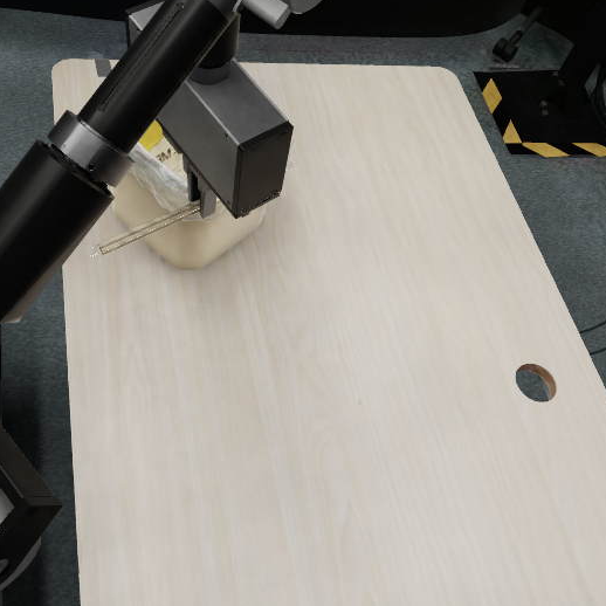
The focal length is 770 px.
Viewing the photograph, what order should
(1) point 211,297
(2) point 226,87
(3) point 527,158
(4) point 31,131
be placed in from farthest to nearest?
(3) point 527,158 > (4) point 31,131 > (1) point 211,297 > (2) point 226,87

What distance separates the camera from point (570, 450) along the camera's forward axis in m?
0.843

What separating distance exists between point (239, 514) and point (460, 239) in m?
0.466

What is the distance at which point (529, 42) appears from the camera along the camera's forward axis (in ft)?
7.548

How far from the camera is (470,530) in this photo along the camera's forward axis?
2.516 feet

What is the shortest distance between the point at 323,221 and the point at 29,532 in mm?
627

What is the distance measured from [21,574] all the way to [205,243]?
681mm

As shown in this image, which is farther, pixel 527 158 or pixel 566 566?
pixel 527 158

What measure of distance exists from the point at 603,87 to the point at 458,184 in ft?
4.753

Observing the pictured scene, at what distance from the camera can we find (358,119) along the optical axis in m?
1.082

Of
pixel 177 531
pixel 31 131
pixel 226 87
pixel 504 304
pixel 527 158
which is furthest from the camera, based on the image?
pixel 527 158

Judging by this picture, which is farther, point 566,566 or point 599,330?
point 599,330

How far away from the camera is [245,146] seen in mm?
517

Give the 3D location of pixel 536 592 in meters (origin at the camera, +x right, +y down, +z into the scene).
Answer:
(0.225, 0.279, 0.745)

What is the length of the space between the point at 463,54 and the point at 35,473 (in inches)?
80.78

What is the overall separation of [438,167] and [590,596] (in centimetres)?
56.9

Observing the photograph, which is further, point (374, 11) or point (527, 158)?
point (527, 158)

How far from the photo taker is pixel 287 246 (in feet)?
3.036

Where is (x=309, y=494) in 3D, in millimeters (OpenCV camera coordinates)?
(6, 187, 754)

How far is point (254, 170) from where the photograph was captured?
545 millimetres

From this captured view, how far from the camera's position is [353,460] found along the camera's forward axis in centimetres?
78.4

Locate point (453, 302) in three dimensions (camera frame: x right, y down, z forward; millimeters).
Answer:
(181, -1, 928)

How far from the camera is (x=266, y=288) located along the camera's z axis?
34.79 inches
